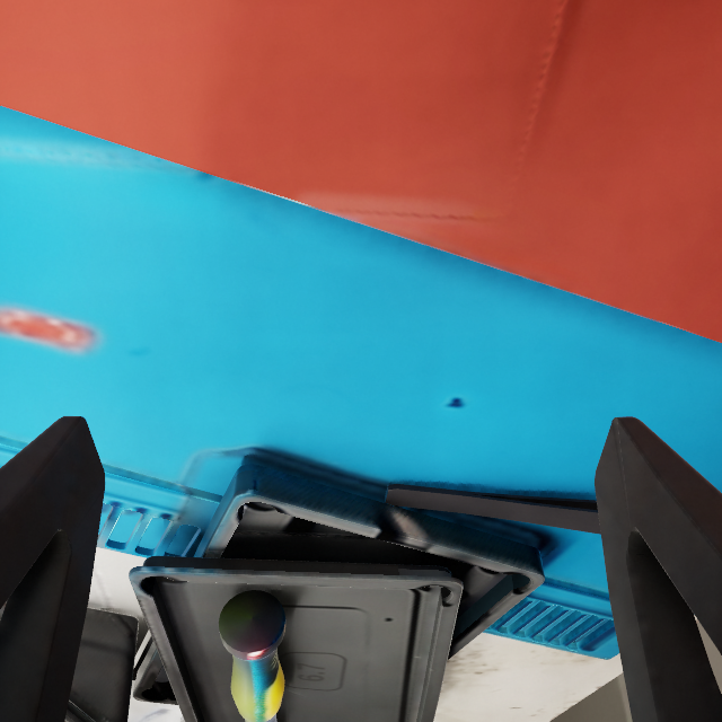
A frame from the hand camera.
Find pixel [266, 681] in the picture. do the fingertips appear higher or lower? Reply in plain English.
The fingertips are higher in the picture.
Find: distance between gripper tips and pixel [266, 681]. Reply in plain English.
roughly 131 millimeters
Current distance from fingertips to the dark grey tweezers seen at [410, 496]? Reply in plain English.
Something like 87 millimeters.
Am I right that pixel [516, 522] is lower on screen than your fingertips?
Yes.
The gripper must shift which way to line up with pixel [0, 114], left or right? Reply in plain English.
left
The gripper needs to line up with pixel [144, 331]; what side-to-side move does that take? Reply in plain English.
I'd say 42 millimeters left.
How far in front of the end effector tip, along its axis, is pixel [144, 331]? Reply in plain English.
Roughly 48 millimeters.
